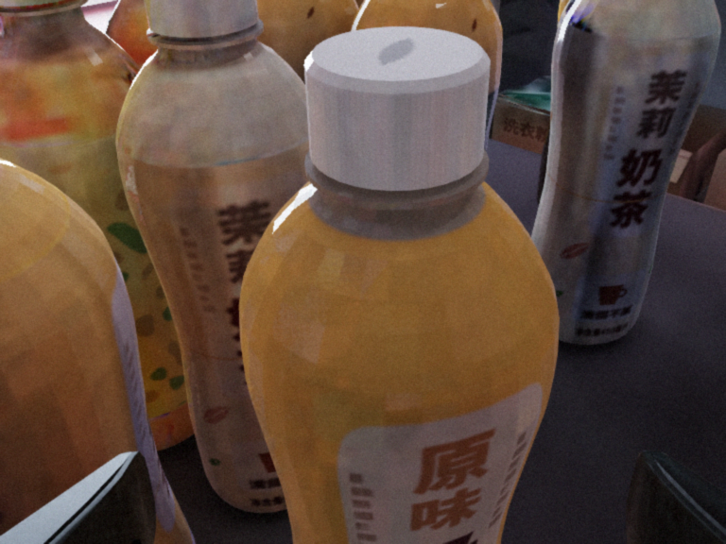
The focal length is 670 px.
camera depth of pixel (433,58) ... 4.2 inches
pixel (611,304) depth ... 13.4 inches
distance between pixel (40,231) and pixel (379,391) ... 3.0 inches
